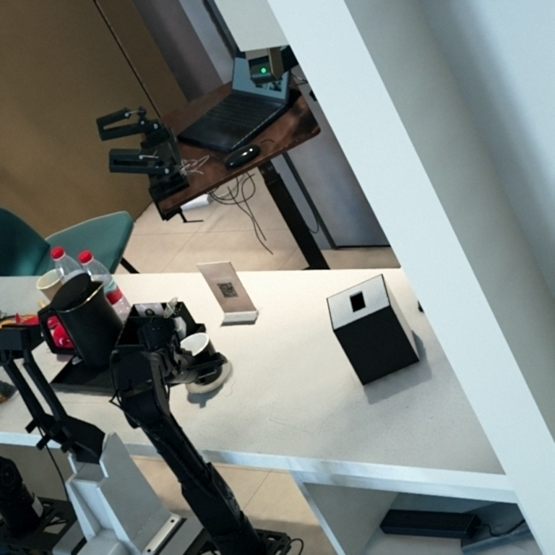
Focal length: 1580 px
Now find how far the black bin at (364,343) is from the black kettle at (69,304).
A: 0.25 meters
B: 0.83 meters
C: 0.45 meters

B

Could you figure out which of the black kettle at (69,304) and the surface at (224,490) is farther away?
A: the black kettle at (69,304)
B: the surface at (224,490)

A

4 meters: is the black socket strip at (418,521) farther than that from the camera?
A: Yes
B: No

B

